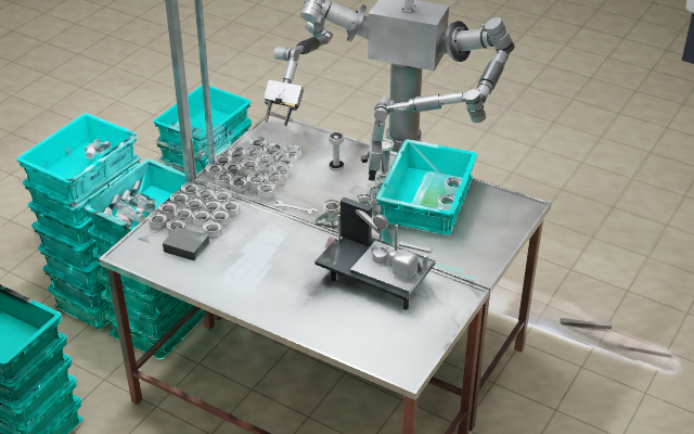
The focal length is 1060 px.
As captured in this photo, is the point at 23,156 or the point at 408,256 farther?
the point at 23,156

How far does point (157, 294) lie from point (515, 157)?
2.408 metres

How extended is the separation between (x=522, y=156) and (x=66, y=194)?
2.715m

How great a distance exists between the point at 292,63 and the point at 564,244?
1.870 meters

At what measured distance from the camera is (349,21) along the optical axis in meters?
4.454

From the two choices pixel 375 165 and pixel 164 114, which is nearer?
pixel 375 165

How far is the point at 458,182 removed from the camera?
4.468 m

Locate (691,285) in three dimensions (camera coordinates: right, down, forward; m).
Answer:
(1.700, 0.340, 5.249)

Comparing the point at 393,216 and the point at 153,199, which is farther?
the point at 153,199

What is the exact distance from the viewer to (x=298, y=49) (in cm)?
456.6

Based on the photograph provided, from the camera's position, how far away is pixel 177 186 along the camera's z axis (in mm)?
4732

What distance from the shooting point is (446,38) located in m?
4.318

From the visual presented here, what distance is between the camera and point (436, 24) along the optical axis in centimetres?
429.2

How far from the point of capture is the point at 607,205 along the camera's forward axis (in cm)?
574.8

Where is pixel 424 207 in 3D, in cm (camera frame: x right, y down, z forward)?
(30.5, -3.6, 417.6)

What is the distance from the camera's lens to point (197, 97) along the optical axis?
18.806 feet

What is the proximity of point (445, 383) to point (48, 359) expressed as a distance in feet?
5.325
